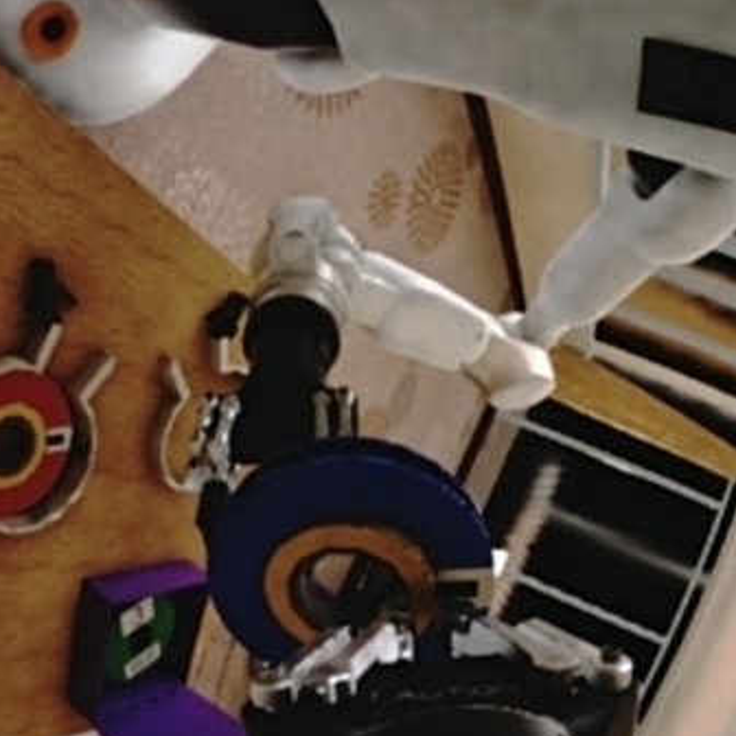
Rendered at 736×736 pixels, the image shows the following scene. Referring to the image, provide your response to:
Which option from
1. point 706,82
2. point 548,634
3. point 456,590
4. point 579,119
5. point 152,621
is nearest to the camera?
point 548,634

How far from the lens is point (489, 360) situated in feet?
2.079

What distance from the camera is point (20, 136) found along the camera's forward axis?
13.22 inches

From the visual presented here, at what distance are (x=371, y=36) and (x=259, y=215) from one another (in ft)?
4.071

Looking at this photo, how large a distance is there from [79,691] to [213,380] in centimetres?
39.6

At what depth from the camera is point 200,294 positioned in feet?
1.852

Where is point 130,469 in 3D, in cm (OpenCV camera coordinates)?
(-25.4, 9.8, 54.2)

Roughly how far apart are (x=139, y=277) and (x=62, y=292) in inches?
3.89

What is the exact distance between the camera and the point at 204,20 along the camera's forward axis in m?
0.484

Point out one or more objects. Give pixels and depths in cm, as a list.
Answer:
- blue reel (360, 476): 20.3 cm

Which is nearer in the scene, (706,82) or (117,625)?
(706,82)

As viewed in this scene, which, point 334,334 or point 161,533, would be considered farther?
point 161,533

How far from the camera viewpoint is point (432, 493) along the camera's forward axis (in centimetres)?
20.4

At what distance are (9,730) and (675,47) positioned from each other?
0.825 meters

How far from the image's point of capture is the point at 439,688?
10.9 cm

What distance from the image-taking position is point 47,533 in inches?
17.92

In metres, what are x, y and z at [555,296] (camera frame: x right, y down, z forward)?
(0.205, -0.085, 0.590)

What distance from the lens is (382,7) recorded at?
34.6cm
